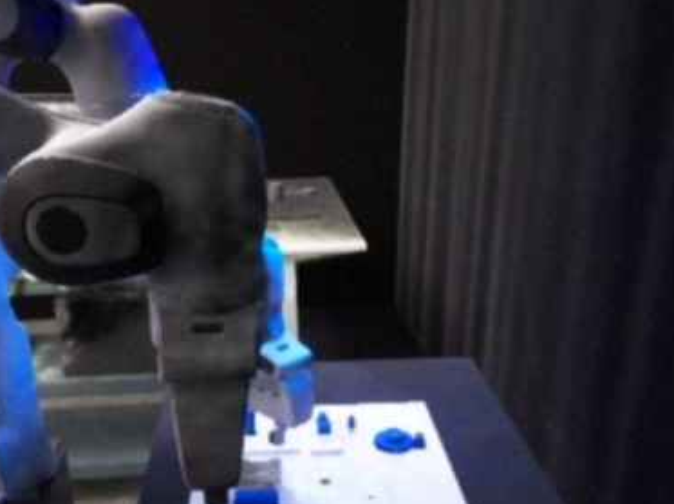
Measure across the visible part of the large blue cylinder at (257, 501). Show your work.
Physical span: about 5.9 cm
Edges: (233, 503), (278, 500)
Span in the image = sqrt((278 - 233)^2 + (503 - 500)^2) = 45 px
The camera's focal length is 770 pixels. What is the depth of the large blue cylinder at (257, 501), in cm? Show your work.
Depth = focal length * physical span / span in the image = 770 * 5.9 / 45 = 101.0 cm
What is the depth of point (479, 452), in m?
1.219
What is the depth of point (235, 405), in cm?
50.7
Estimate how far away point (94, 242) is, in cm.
49.3
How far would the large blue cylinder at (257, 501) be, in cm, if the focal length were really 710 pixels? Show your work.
Depth = focal length * physical span / span in the image = 710 * 5.9 / 45 = 93.1 cm
